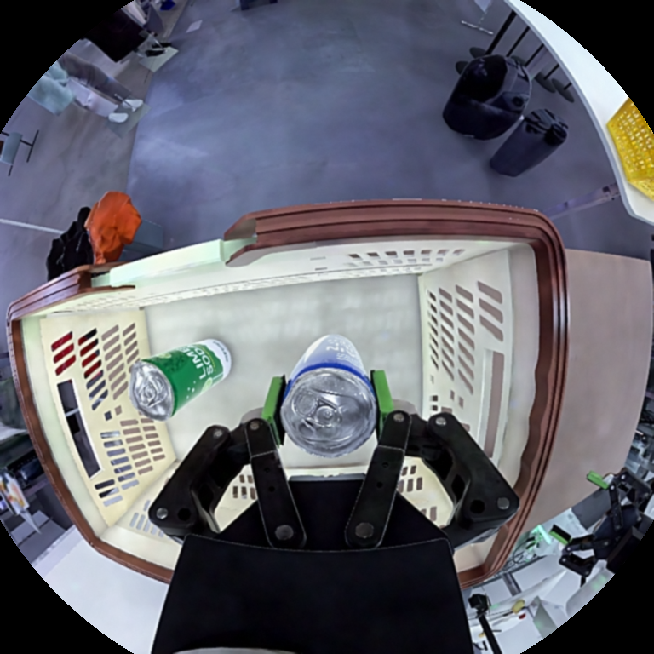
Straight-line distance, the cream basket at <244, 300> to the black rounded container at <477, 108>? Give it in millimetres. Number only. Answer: 1429
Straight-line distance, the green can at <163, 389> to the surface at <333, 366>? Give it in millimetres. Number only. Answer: 143
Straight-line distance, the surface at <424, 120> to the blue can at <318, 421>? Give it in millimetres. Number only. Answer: 1638
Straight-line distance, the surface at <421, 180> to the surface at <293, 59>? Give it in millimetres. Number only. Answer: 1212
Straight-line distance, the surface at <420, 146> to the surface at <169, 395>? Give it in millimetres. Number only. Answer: 1507
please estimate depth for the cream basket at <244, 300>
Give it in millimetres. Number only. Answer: 295
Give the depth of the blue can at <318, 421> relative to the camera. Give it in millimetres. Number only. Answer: 124
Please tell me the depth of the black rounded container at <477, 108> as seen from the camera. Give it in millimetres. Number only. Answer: 812
